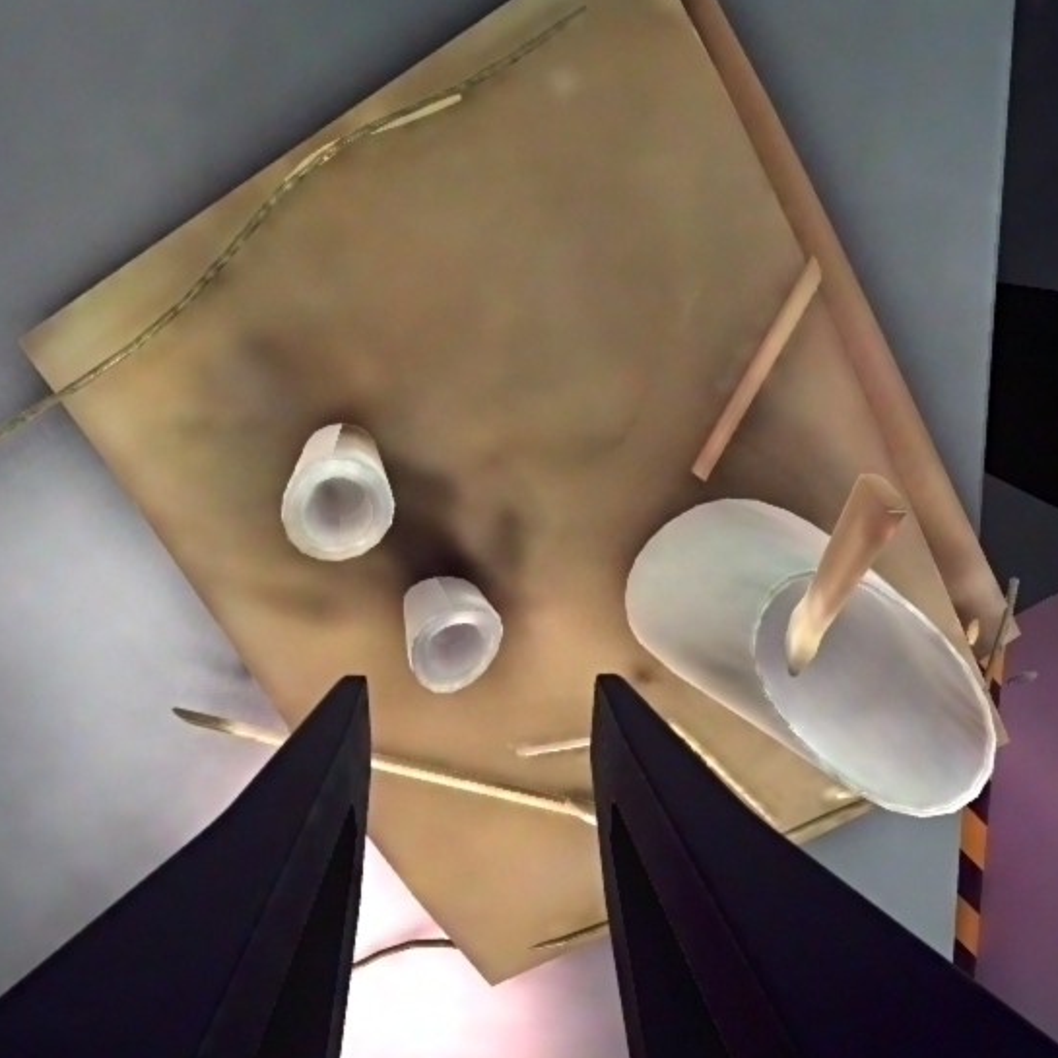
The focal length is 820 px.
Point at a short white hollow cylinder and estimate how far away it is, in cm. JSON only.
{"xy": [323, 492], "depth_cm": 12.5}
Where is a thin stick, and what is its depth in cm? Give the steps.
Pixel: (740, 396)
Opposite edges: (697, 475), (818, 264)
Size in pixels = √((818 − 697)² + (475 − 264)²) = 243 px
True size ≈ 4.3 cm
Depth = focal length × true size / size in pixels = 820 × 4.3 / 243 = 14.5 cm
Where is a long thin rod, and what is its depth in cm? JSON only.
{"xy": [437, 773], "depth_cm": 16.5}
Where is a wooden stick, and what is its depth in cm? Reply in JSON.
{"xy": [812, 620], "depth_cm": 11.0}
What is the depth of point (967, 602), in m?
0.17
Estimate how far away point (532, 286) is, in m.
0.14
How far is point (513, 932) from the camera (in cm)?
17.8
